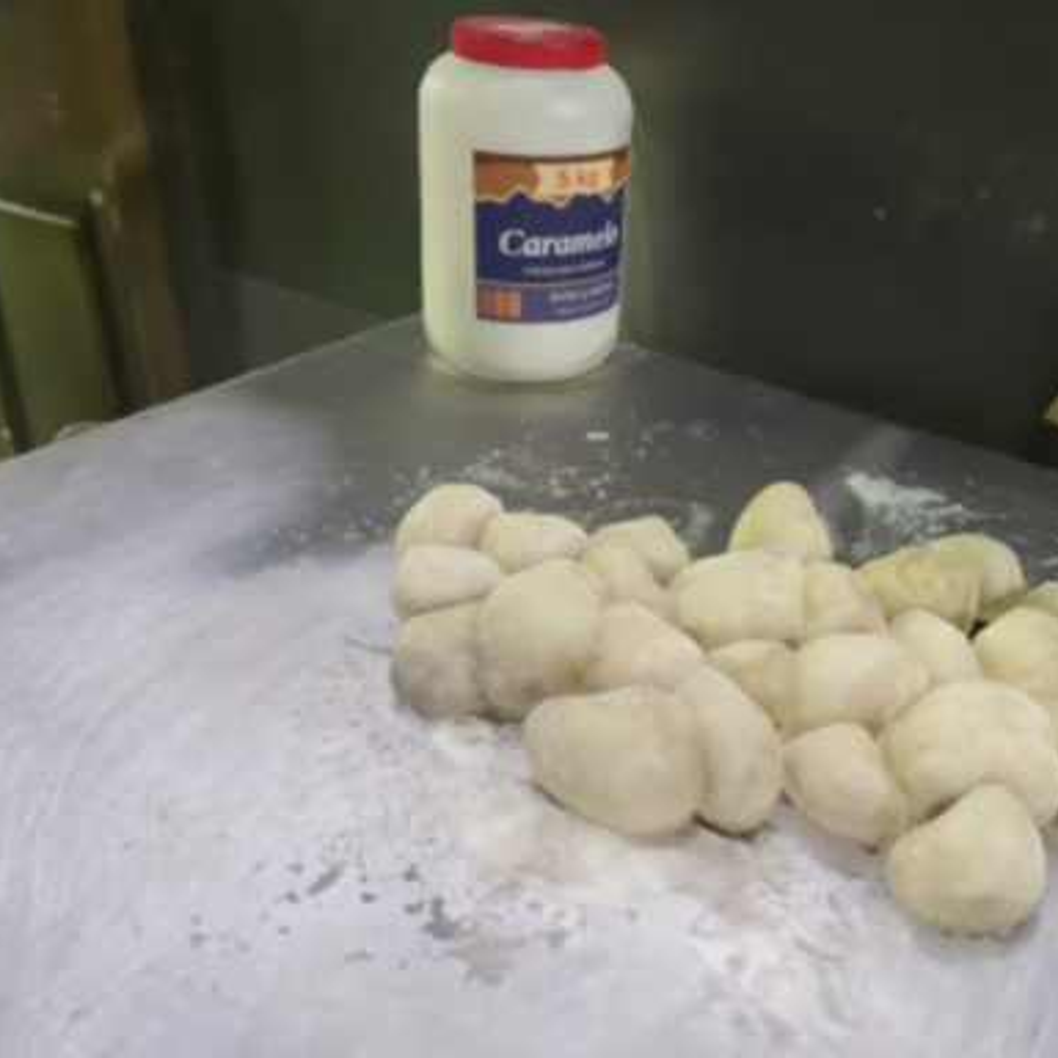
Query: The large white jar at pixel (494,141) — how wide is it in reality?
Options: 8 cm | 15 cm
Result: 15 cm
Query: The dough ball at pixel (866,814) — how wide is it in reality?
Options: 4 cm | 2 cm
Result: 4 cm
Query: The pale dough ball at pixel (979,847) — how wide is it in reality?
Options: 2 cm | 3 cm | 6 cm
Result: 6 cm
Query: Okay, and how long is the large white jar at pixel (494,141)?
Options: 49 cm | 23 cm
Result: 23 cm
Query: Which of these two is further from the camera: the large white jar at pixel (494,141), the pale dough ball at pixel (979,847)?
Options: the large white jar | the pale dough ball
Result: the large white jar
